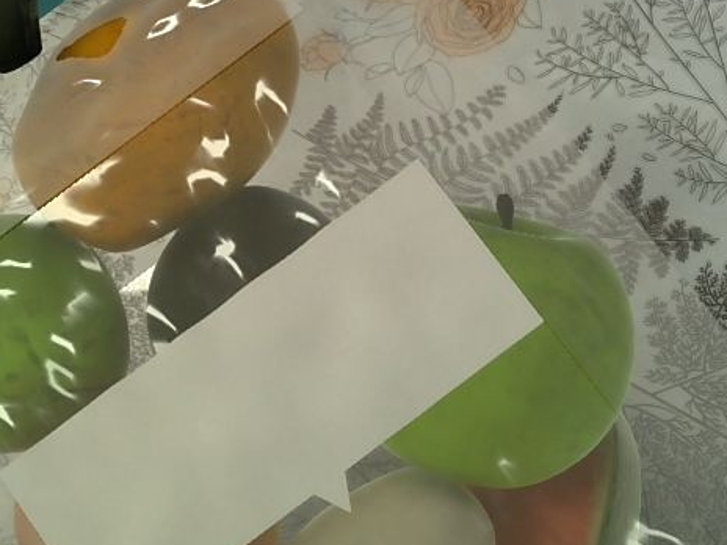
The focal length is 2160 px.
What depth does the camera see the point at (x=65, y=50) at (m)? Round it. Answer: ~0.60m
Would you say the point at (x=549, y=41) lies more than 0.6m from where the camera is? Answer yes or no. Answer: Yes
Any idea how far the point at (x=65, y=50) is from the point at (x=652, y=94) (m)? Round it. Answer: ~0.23m
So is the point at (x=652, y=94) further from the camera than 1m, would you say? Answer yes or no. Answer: No
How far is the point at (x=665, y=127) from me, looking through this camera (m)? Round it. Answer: ~0.73m
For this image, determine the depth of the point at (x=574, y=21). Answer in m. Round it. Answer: ~0.76m
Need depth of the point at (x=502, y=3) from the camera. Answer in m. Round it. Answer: ~0.78m
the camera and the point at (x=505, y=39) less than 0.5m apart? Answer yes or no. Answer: No
